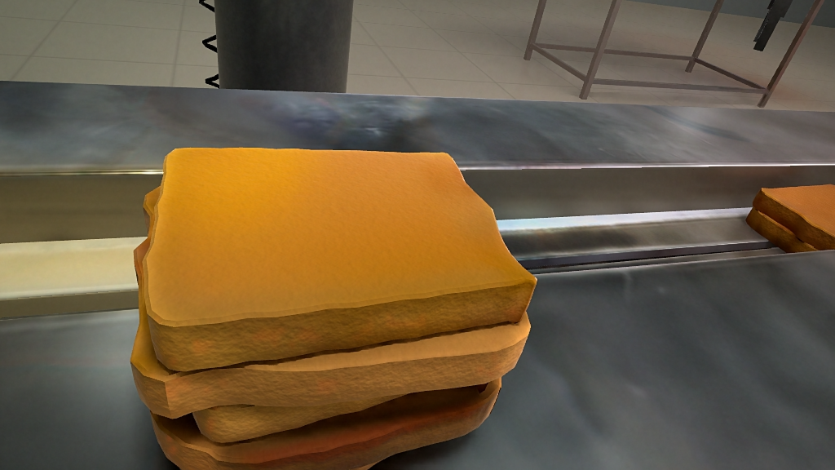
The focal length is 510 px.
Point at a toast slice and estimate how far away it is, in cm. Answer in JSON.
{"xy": [223, 216], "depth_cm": 11.4}
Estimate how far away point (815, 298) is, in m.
0.248
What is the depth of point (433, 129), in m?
0.342
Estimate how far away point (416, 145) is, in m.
0.316
